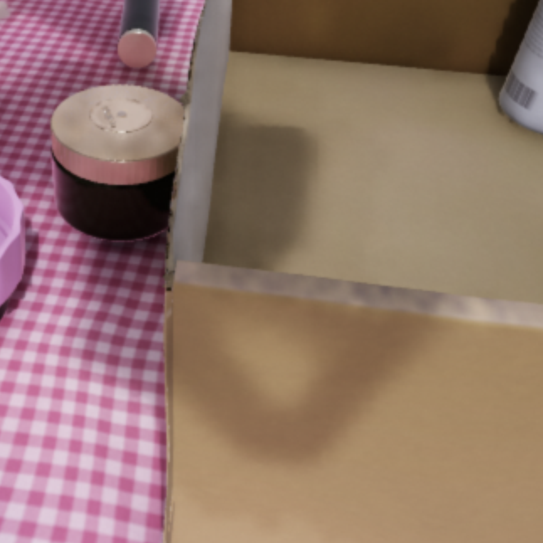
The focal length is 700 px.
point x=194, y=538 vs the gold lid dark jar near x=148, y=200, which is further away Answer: The gold lid dark jar near x=148, y=200, I'd say.
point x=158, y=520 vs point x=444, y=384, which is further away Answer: Point x=158, y=520, I'd say.
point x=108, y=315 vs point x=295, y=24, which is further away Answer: Point x=295, y=24, I'd say.
